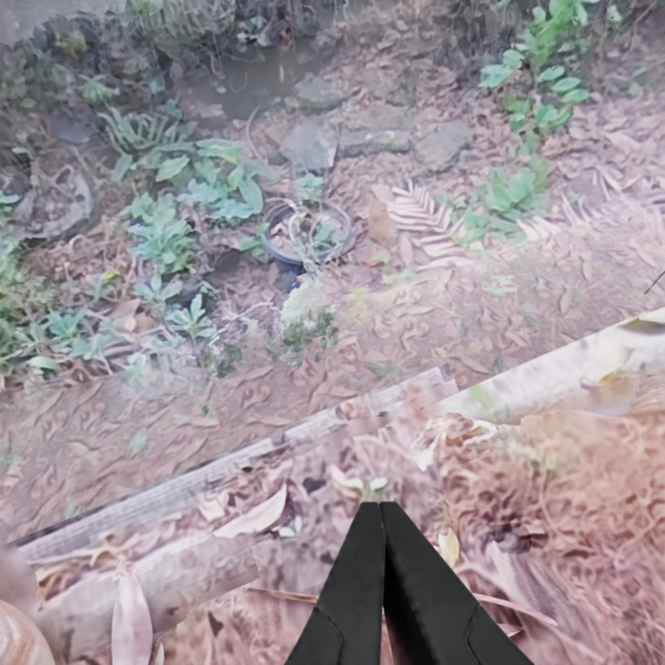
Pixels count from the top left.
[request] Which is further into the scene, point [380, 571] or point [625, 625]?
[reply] point [625, 625]
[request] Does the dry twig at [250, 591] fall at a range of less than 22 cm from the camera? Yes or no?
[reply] no
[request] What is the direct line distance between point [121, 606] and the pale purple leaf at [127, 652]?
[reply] 2.8 cm
